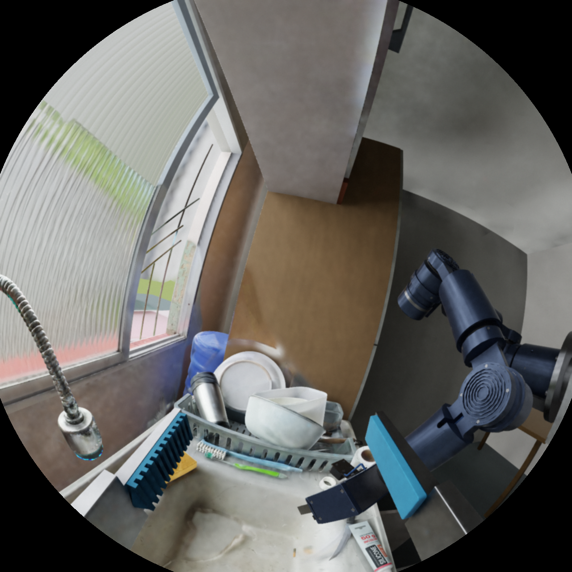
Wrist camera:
Q1. Of the green toothbrush at (249,468) and the ribbed window at (135,279), is the latter farther from the camera? Format: JSON
A1. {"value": true}

Q2. I need to know if the large white bowl at (273,430) is closer than 50 centimetres to the camera. Format: JSON
A2. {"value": true}

Q3. Estimate the camera's range to the blue brush at (201,446). (in centimeters) A rough figure will do. Format: JSON
A3. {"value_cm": 36}

Q4. Can you estimate how far the large white bowl at (273,430) is from the green toothbrush at (249,468)? (in centimeters) A rough figure will do. Format: JSON
A4. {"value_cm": 12}

Q5. Which is further into the scene, the point at (259,364) or the flexible metal tap at (90,423)? Format: JSON
A5. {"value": "point at (259,364)"}

Q6. The point at (403,344) vs the point at (272,370): is the first one farther from the camera? Format: JSON
A6. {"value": true}

